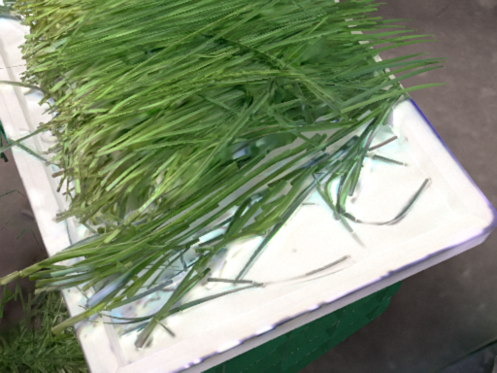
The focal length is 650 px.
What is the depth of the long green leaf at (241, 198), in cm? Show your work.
Physical span ~ 40.3 cm
Opposite edges: (86, 303), (378, 107)
Span in pixels = sqrt((378 - 86)**2 + (303 - 107)**2) = 352 px
Depth = focal length * physical span / span in pixels = 650 * 40.3 / 352 = 74.4 cm
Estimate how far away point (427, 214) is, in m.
0.728
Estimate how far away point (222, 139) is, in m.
0.709
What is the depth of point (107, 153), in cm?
68.2
